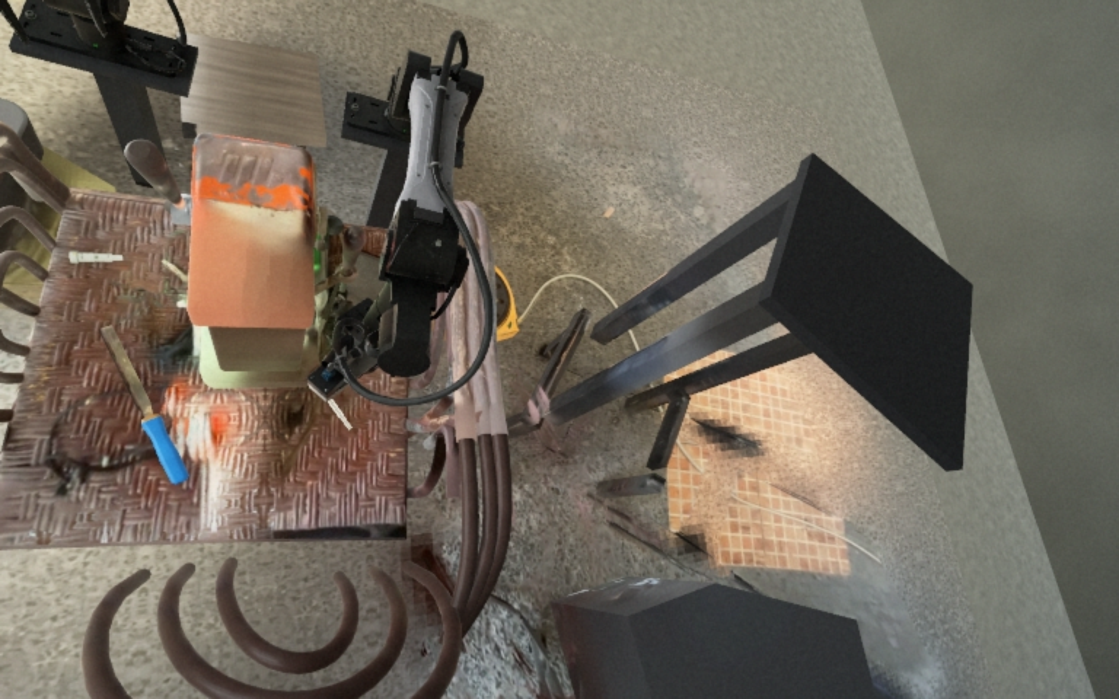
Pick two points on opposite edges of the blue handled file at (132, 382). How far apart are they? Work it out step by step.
Physical size: about 24.0 cm
Edges: (104, 327), (182, 481)
Size in the image = sqrt((182 - 104)^2 + (481 - 327)^2) = 173 px
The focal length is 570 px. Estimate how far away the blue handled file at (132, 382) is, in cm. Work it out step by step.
Distance from the camera = focal length * physical size / size in the image = 570 * 24.0 / 173 = 79.1 cm
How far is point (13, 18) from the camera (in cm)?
53.9
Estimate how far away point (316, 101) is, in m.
1.241
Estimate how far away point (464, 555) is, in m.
0.646
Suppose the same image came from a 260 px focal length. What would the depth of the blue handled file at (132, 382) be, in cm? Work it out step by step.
Distance from the camera = focal length * physical size / size in the image = 260 * 24.0 / 173 = 36.1 cm
